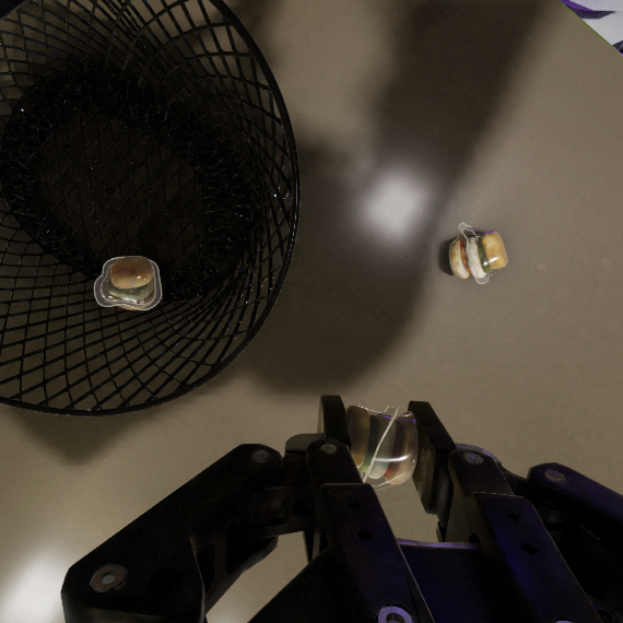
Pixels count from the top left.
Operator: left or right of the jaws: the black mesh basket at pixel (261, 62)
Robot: Left, as far as I can tell.
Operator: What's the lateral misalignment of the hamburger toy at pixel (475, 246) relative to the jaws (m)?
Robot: 0.071 meters right, roughly.
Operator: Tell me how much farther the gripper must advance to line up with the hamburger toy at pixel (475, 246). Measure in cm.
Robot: The hamburger toy at pixel (475, 246) is 11.0 centimeters ahead.
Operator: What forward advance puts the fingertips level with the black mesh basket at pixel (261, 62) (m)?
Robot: The black mesh basket at pixel (261, 62) is 0.019 meters ahead.
